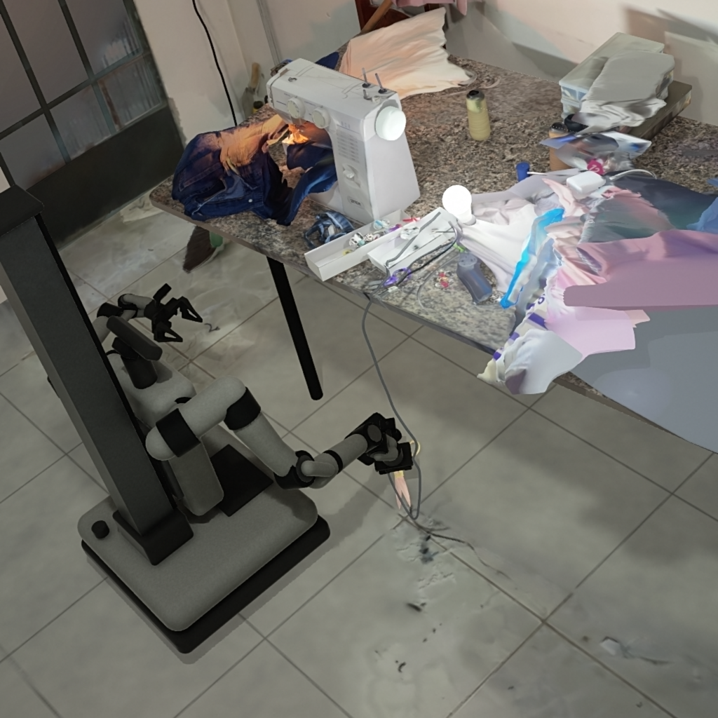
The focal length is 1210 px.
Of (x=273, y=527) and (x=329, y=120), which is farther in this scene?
(x=273, y=527)

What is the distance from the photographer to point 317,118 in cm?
263.3

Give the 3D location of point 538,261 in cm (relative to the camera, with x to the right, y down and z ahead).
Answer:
(36.0, -19.6, 242.9)

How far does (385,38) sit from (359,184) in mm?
716

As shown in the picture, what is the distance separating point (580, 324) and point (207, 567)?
46.66 inches

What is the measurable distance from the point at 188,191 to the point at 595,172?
3.237 feet

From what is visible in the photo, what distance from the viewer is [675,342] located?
224.7 centimetres

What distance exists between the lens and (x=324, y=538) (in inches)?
121.91

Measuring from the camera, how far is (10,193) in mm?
2379

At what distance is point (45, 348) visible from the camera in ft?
8.215

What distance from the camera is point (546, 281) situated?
233.9cm

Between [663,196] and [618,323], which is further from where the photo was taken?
[663,196]

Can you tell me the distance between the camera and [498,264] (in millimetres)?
2503

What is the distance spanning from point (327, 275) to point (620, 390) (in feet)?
2.359

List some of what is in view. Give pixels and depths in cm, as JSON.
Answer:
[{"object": "white light bulb", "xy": [456, 202], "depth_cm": 246.7}, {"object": "white accessory tray", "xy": [334, 259], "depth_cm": 268.4}, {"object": "crumpled grey cloth", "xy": [627, 82], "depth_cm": 267.5}, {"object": "white sewing machine", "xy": [343, 114], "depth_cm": 259.1}, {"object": "blue denim jeans", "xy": [233, 162], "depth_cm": 293.0}]

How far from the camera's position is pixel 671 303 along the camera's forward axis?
2.158 m

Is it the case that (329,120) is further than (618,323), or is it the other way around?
(329,120)

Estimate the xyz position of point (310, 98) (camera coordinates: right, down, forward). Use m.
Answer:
(-0.105, -0.570, 2.651)
